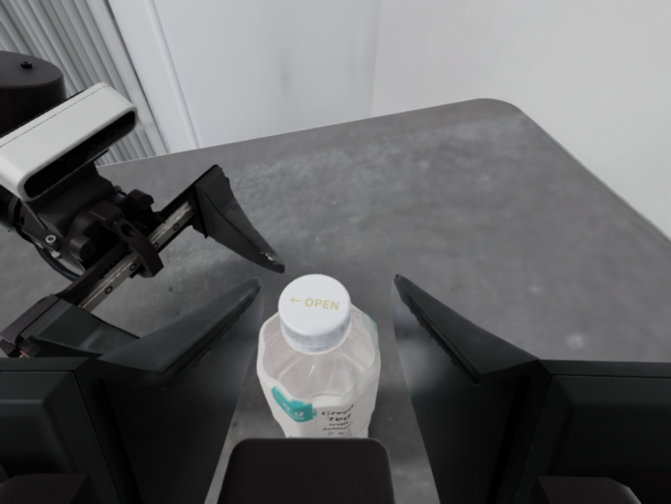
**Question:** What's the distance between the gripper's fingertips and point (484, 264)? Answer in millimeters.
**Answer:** About 351 millimeters.

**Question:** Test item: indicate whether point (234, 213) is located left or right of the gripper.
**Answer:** Left.

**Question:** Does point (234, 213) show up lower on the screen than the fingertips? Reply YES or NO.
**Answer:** NO.

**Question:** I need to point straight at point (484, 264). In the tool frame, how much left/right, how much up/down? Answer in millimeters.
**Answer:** 171 millimeters right / 134 millimeters down.

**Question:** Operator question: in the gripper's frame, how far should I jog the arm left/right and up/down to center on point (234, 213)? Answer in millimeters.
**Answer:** 66 millimeters left / 27 millimeters down.

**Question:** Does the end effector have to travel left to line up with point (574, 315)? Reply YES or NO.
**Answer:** NO.

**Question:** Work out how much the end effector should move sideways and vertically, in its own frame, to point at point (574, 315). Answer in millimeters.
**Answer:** 246 millimeters right / 161 millimeters down.

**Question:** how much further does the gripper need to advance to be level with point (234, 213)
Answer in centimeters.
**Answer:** About 14.7 centimeters.

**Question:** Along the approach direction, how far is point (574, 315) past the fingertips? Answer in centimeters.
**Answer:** About 21.6 centimeters.

